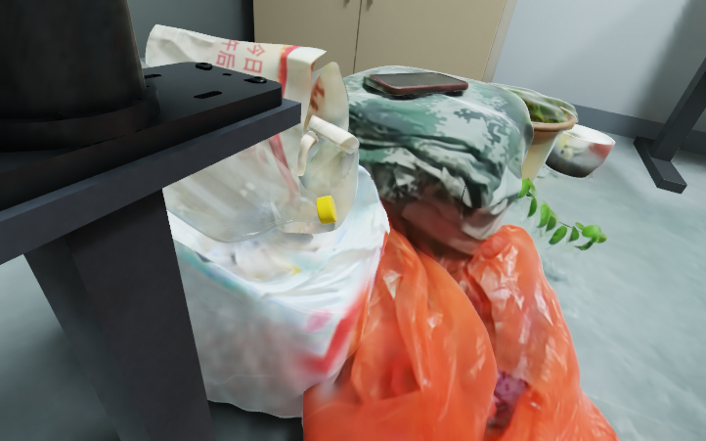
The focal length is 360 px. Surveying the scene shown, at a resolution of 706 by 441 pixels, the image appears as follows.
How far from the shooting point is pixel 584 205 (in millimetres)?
1022

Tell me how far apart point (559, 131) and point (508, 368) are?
621mm

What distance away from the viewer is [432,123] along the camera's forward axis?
45.2 centimetres

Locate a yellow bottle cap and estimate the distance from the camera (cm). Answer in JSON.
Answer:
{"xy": [327, 202], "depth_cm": 32.6}

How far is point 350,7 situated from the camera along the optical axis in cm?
146.0

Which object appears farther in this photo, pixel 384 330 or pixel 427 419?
pixel 384 330

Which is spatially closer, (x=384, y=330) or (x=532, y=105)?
(x=384, y=330)

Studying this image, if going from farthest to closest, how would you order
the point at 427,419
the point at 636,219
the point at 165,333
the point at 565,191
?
the point at 565,191 > the point at 636,219 > the point at 427,419 > the point at 165,333

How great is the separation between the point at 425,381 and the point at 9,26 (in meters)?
0.324

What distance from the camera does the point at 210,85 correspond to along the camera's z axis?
18.1 centimetres

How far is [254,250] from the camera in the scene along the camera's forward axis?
0.402 m

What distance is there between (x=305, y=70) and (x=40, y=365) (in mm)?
526

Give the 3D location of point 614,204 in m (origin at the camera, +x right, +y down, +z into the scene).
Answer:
(0.774, -0.047, 1.048)

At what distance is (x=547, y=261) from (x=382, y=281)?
1.676 feet

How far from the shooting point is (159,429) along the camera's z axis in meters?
0.223

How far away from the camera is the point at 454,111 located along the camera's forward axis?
18.72 inches

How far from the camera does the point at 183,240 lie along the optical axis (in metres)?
0.365

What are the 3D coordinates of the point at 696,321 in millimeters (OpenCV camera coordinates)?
(659, 192, 681)

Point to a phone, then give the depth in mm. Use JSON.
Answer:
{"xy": [415, 80], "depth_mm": 549}
